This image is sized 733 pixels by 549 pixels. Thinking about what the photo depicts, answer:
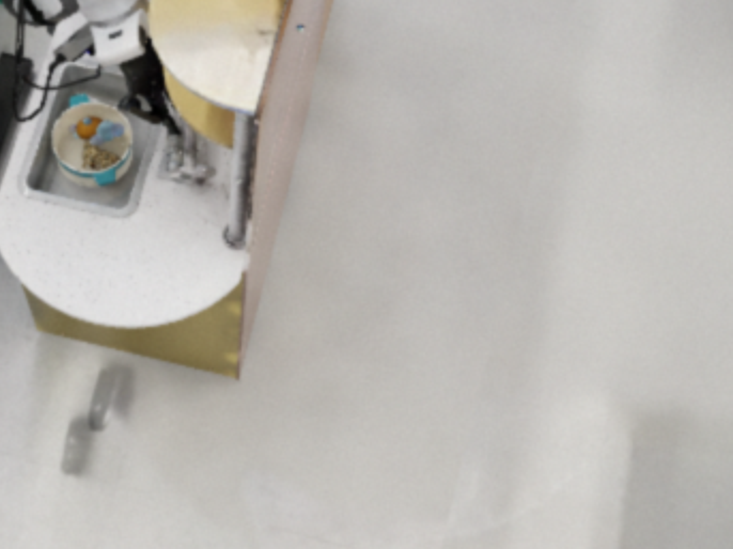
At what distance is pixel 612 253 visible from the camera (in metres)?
2.665

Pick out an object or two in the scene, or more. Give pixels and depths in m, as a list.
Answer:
- pot [60,144]: 2.055 m

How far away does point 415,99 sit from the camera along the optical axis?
2755mm

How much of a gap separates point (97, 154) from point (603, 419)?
3.590 feet

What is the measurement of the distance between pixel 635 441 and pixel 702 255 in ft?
1.380

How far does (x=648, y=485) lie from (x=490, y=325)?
41.4cm

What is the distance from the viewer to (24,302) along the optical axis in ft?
8.141

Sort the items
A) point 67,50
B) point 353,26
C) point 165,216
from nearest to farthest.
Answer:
point 67,50, point 165,216, point 353,26

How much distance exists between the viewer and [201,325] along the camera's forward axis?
7.405 feet

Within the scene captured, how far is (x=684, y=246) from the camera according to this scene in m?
2.688

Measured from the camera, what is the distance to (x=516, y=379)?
99.81 inches

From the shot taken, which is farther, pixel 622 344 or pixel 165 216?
pixel 622 344

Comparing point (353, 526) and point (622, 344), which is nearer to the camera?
point (353, 526)

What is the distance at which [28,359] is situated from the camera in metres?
2.437

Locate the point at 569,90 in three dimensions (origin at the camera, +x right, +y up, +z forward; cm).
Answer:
(41.9, 38.1, 280.4)

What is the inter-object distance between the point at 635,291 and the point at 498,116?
1.496 feet

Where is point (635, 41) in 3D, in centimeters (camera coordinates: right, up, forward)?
(56.7, 49.2, 287.1)

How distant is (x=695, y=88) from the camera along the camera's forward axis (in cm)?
284.0
